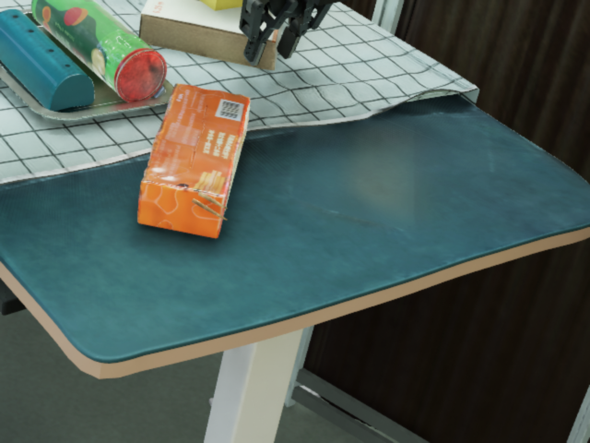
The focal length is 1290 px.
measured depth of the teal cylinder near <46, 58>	4.8ft
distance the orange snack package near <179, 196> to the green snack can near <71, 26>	1.2ft
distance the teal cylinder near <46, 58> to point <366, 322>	2.7ft
